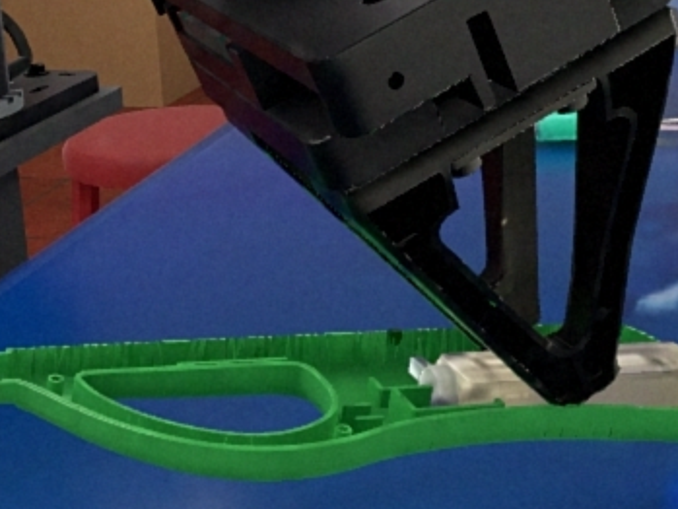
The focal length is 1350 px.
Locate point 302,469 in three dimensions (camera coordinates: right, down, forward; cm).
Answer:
(-0.6, 3.6, 23.0)

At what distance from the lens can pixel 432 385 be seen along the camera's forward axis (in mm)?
260

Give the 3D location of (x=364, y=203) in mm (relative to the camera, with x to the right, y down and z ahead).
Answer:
(4, -8, 208)

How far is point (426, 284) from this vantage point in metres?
0.23

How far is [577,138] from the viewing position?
0.799 feet

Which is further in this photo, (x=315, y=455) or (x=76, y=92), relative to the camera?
(x=76, y=92)

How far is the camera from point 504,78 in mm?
194

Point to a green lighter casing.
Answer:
[356,428]

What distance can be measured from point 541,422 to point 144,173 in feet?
4.83

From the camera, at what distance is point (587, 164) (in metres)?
0.24

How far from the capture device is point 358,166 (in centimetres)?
20.5

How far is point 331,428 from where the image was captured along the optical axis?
0.794 ft

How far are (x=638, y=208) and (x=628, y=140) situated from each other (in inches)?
0.69

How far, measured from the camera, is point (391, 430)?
24.0 cm

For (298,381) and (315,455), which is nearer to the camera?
(315,455)

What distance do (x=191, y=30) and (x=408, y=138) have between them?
5.7cm

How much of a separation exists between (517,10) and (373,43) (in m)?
0.02

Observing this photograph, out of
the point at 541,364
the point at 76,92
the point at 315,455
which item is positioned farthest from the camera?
the point at 76,92
